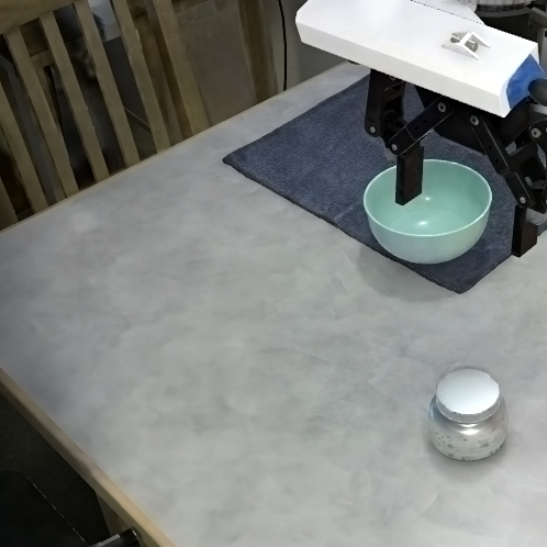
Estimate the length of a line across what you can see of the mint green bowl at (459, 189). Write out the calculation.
Actual size ~ 14.8 cm
Edges: (366, 211), (488, 211)
Apparent size = 488 - 366 = 122 px
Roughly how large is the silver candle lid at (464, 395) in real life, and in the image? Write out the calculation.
Actual size ~ 6.2 cm
Edges: (436, 395), (499, 395)
Apparent size = 499 - 436 = 63 px
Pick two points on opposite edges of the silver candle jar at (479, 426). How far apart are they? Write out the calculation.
Actual size ~ 7.7 cm
Edges: (429, 428), (507, 426)
Apparent size = sqrt((507 - 429)**2 + (428 - 426)**2) = 78 px
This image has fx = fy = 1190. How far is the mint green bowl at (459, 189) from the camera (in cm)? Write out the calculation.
Distance from the camera = focal length * actual size / apparent size = 1190 * 14.8 / 122 = 144.4 cm
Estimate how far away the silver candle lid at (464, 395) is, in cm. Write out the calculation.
Distance from the camera = focal length * actual size / apparent size = 1190 * 6.2 / 63 = 117.1 cm
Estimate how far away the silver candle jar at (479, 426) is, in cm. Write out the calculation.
Distance from the camera = focal length * actual size / apparent size = 1190 * 7.7 / 78 = 117.5 cm
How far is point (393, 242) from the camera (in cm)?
135.7
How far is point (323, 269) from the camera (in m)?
1.42
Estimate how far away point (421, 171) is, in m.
0.80
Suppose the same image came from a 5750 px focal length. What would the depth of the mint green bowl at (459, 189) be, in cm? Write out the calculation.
Distance from the camera = focal length * actual size / apparent size = 5750 * 14.8 / 122 = 697.5 cm
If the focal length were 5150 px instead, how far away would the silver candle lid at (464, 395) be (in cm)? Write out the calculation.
Distance from the camera = focal length * actual size / apparent size = 5150 * 6.2 / 63 = 506.8 cm
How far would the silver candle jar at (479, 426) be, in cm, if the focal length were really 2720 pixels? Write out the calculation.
Distance from the camera = focal length * actual size / apparent size = 2720 * 7.7 / 78 = 268.5 cm
